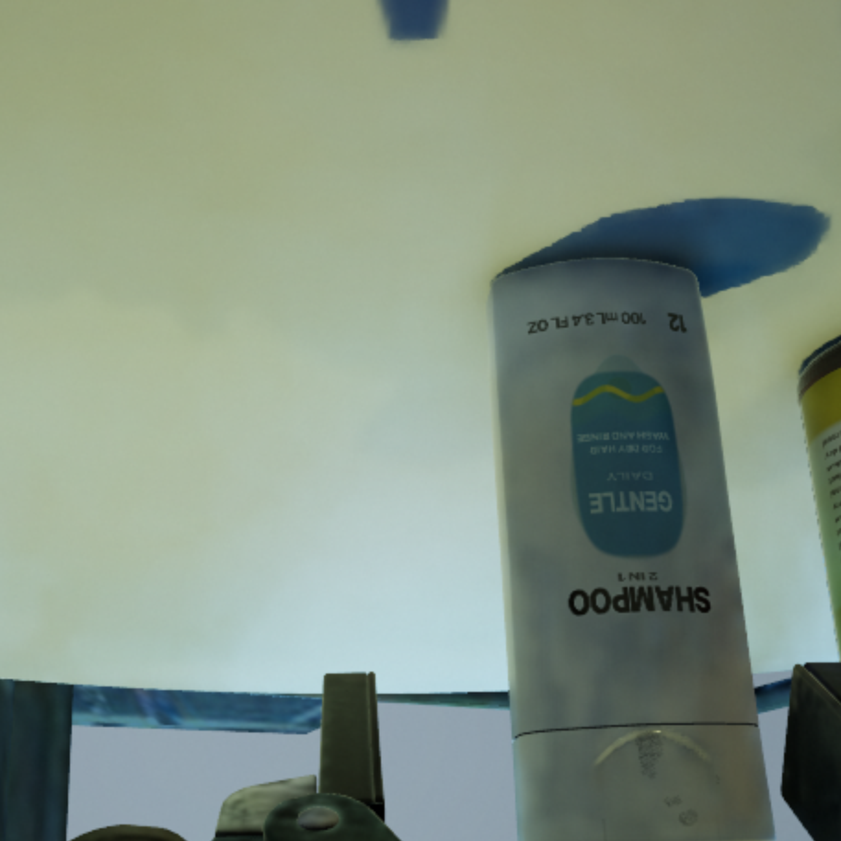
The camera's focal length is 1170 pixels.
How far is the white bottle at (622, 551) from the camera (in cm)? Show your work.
Actual size ≈ 9.6 cm
Opposite edges: (602, 257), (634, 726)
Size in the image = √((634 - 602)² + (726 - 257)²) = 470 px
Depth = focal length × actual size / size in the image = 1170 × 9.6 / 470 = 23.9 cm
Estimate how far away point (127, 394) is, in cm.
29.6
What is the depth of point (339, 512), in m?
0.386
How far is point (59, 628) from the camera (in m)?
0.523
